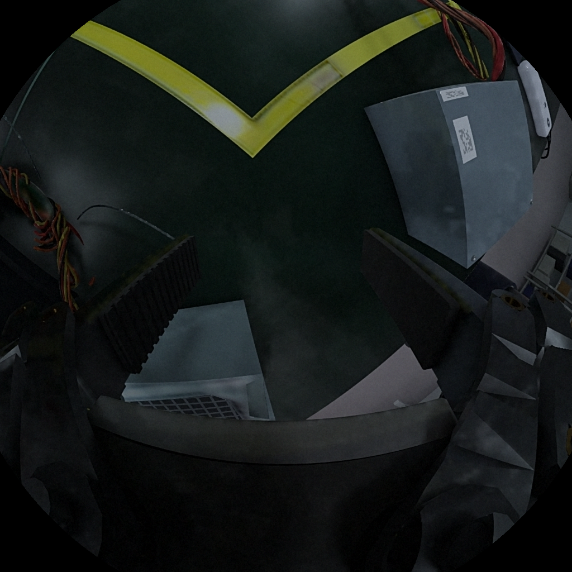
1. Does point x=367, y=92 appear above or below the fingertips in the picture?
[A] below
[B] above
[B] above
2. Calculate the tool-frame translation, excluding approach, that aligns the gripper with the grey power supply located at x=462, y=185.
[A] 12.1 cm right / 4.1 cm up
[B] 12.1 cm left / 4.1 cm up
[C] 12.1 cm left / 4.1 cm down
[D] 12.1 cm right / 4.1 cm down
[A] 12.1 cm right / 4.1 cm up
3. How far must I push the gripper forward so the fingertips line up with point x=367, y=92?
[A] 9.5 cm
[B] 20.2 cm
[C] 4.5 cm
[A] 9.5 cm
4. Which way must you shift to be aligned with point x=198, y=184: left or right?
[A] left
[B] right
[A] left
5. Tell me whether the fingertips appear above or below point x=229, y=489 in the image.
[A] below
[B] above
[B] above
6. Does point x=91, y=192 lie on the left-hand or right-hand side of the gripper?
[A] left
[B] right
[A] left
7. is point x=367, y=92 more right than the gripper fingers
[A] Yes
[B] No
[A] Yes
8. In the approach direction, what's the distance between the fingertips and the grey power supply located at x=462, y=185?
2.0 cm
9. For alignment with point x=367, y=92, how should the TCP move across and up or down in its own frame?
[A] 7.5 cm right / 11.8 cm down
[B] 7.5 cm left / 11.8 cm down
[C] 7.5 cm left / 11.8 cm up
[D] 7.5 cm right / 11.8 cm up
[D] 7.5 cm right / 11.8 cm up
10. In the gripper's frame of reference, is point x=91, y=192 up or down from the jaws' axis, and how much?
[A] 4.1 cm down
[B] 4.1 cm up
[B] 4.1 cm up
